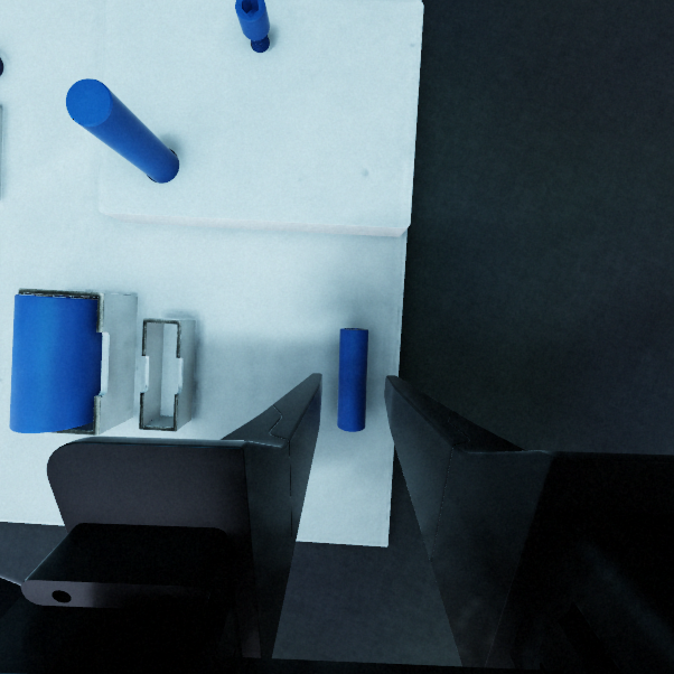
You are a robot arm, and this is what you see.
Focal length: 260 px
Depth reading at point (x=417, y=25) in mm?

109

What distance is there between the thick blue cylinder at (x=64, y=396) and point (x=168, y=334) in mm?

46

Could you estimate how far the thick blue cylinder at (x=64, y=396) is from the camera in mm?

110

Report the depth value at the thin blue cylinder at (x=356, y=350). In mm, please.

123

